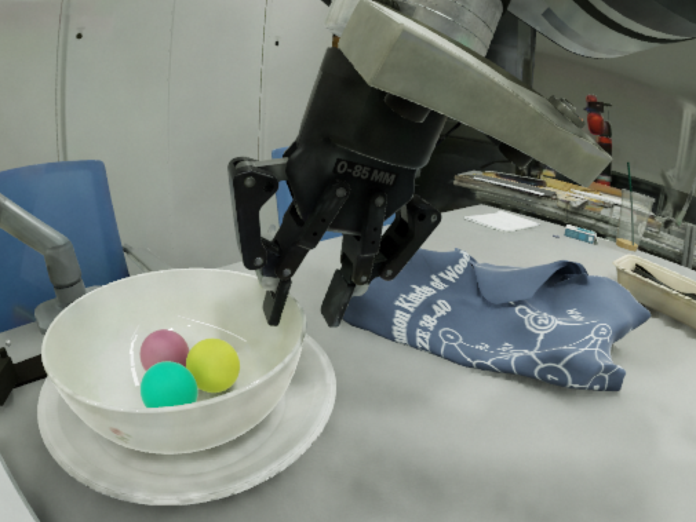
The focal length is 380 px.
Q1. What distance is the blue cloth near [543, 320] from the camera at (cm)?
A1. 34.8 cm

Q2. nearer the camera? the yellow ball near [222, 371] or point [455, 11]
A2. point [455, 11]

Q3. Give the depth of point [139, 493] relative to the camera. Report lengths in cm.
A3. 14.9 cm

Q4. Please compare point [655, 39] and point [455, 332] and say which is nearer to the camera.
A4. point [655, 39]

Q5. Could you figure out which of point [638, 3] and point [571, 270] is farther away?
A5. point [571, 270]

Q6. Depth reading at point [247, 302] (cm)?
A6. 30.1 cm

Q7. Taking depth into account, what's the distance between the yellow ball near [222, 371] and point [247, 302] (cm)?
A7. 7.7 cm

